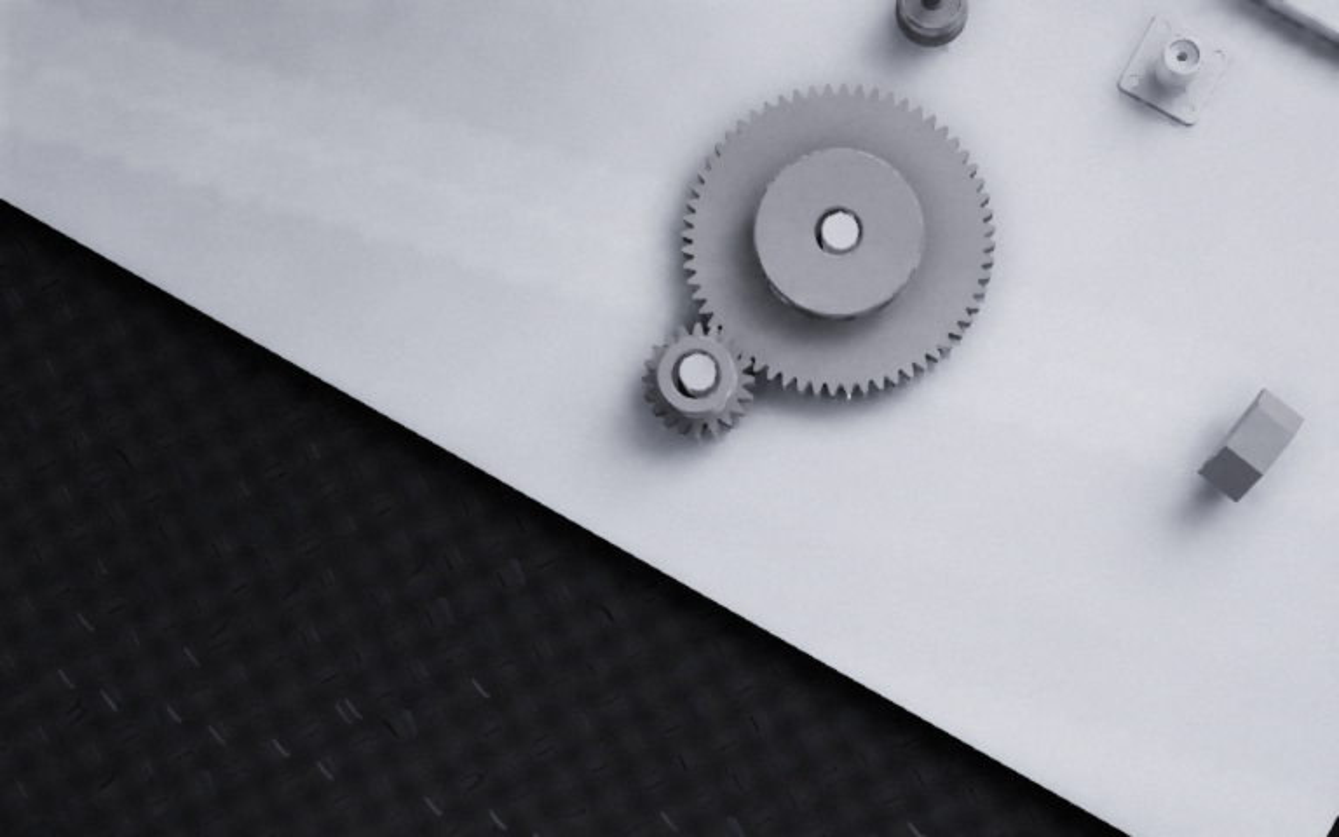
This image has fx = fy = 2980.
Query: With the gripper opened to 8 cm, will the large grey gear located at (900, 190) fit between the fingers? Yes or no?
Result: Yes.
Query: How long do you think the grey block located at (1264, 417) is? (in centimetres)
Result: Approx. 2.1 cm.
Query: Estimate how far the grey block located at (1264, 417) lies from the large grey gear located at (900, 190) in the physical scene. (in centimetres)
Result: Approx. 8.3 cm.
